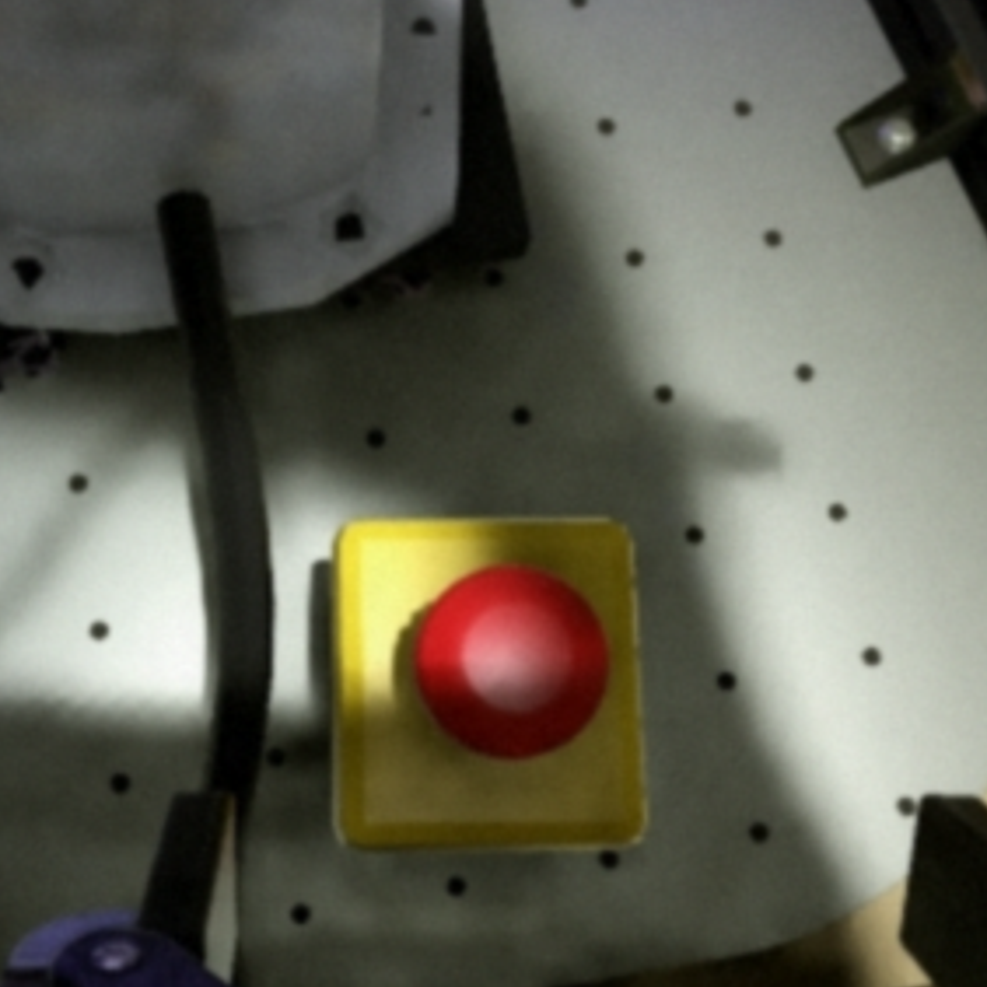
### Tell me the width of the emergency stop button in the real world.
6.7 cm.

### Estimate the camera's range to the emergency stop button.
22.8 cm.

